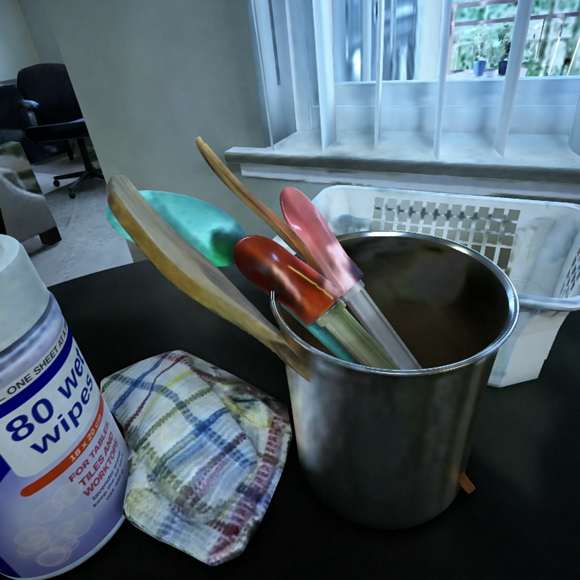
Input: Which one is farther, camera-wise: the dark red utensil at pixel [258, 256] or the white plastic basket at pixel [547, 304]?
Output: The white plastic basket.
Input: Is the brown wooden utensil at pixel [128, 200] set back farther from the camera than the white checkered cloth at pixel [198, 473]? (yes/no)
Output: no
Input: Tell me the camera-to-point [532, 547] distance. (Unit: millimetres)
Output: It's roughly 272mm from the lens.
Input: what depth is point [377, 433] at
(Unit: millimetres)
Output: Roughly 228mm.
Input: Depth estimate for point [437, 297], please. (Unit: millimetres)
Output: Depth: 314mm.
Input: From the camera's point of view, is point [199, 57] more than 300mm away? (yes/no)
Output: yes
